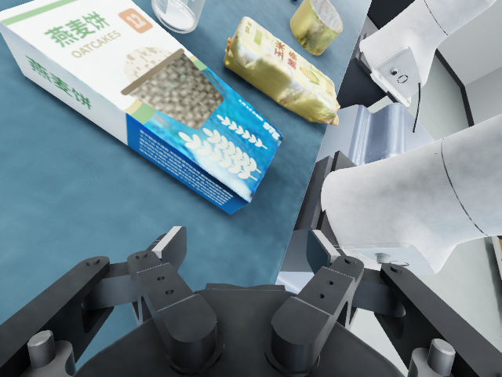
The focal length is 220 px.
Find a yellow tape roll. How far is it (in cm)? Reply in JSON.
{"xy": [322, 24], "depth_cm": 38.1}
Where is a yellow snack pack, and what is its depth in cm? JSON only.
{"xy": [265, 67], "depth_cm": 27.9}
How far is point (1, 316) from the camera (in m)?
0.13
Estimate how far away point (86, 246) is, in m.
0.16
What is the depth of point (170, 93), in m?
0.18
